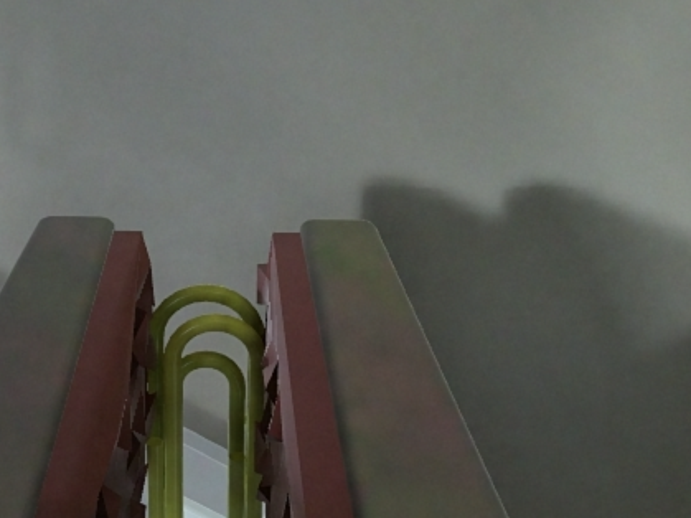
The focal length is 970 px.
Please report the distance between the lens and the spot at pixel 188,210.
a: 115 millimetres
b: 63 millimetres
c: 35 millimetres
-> a
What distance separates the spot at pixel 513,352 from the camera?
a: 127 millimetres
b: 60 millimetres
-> a
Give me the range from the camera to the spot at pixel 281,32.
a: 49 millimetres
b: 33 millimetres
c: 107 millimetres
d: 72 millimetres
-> c
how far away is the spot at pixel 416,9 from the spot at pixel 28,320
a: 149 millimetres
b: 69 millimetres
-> b
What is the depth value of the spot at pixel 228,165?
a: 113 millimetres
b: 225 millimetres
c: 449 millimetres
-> a
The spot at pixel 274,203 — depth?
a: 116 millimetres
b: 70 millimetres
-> a
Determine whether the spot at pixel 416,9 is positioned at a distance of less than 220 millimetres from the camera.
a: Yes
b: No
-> a
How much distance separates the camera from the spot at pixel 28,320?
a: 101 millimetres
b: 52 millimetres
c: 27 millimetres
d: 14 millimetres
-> b
